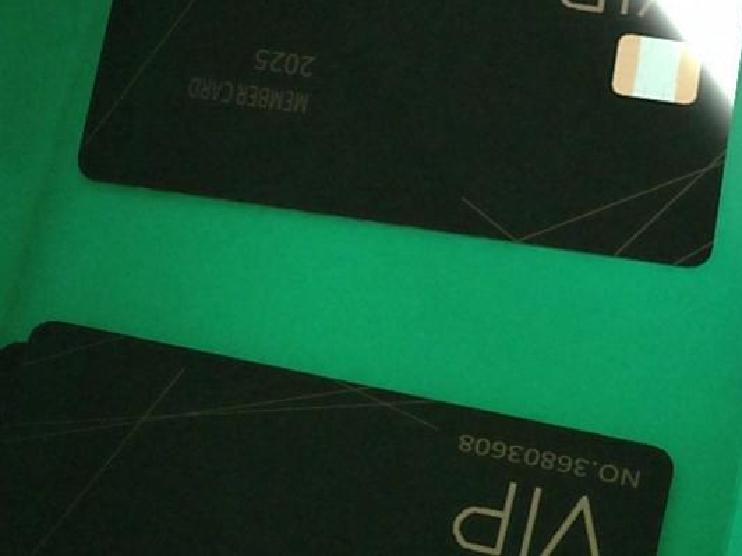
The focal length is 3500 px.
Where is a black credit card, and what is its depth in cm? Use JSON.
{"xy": [497, 107], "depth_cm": 47.1}
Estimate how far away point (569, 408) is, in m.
0.455
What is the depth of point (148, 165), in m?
0.467
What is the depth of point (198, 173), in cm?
46.6
